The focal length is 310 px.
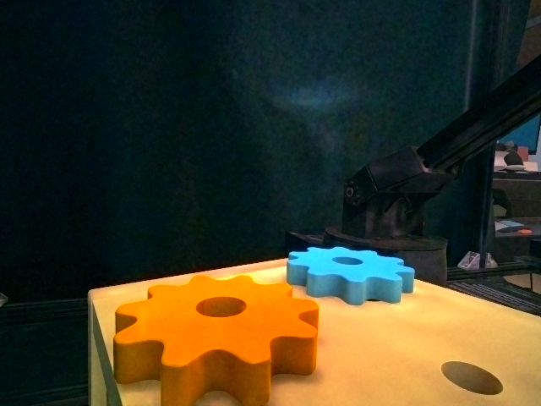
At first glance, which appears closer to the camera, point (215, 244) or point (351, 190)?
point (351, 190)

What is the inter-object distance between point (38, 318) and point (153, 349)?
37.9cm

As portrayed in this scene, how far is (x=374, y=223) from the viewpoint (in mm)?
302

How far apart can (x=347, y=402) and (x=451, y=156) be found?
0.834 feet

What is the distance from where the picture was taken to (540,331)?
0.094 m

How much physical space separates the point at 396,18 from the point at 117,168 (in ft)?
1.592

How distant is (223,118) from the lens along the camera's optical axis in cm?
43.4

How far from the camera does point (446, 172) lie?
0.279m

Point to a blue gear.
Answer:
[384,284]

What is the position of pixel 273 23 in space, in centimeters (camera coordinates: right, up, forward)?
(0.5, 28.5, 48.7)

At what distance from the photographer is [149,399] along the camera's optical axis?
6.1cm

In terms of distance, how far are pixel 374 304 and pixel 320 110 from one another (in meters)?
0.476

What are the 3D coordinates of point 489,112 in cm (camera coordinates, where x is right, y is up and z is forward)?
(16.3, 6.7, 22.8)

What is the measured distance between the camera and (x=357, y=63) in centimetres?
52.6

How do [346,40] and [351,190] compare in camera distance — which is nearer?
[351,190]

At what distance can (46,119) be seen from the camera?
34.7 cm

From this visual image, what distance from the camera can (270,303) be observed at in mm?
86

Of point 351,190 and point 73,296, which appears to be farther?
point 73,296
